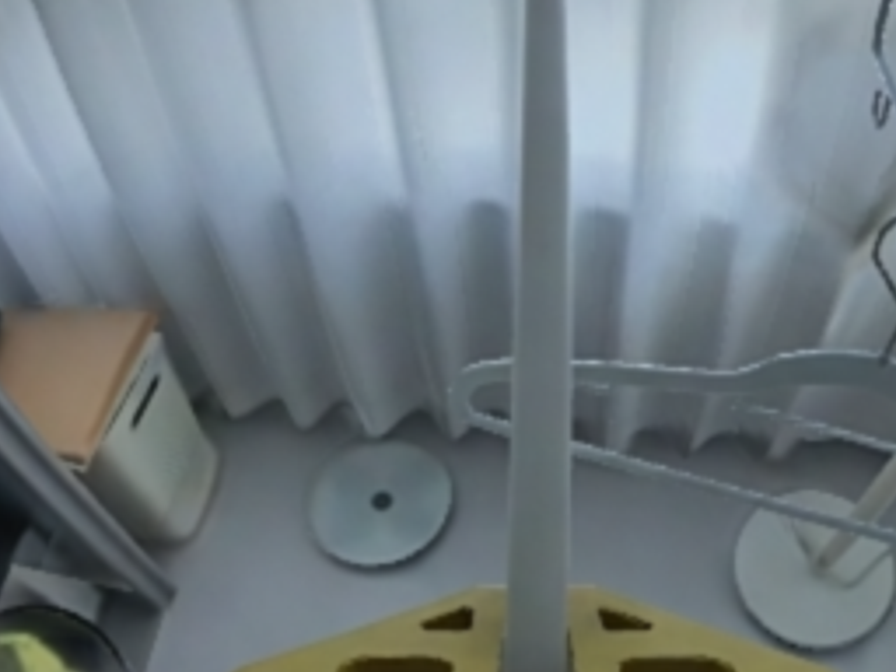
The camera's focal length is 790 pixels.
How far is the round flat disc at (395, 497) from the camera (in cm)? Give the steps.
True size ≈ 29.7 cm
Endpoints: (301, 497), (451, 497)
Size in the image = 451 - 301 = 150 px
Distance = focal length · true size / size in the image = 790 · 29.7 / 150 = 156.4 cm
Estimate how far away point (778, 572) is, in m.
1.343
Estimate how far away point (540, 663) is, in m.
0.075
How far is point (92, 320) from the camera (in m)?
1.363
